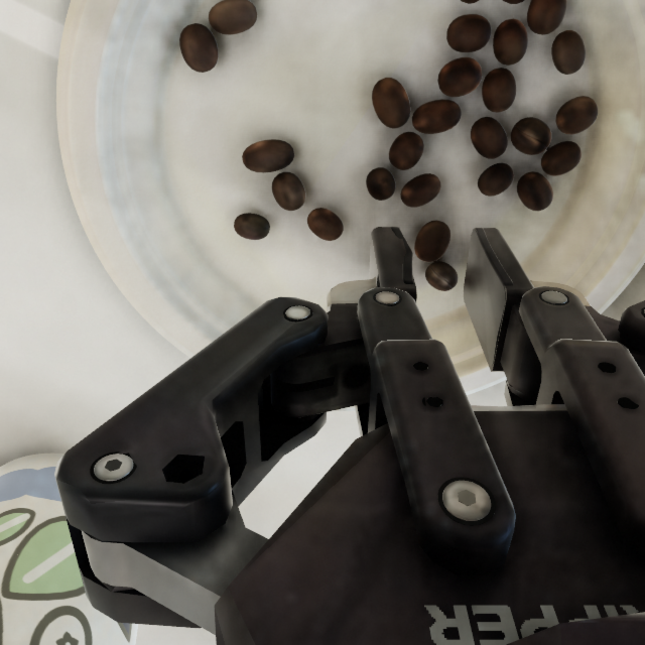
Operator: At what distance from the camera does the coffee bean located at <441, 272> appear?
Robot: 0.179 m
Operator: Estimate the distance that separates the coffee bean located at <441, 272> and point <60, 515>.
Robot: 0.135 m
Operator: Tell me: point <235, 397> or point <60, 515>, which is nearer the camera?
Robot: point <235, 397>
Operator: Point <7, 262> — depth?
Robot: 0.183 m
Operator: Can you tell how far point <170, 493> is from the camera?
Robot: 0.081 m
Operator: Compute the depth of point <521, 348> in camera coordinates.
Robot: 0.131 m
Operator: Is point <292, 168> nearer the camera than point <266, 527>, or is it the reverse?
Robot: point <292, 168>
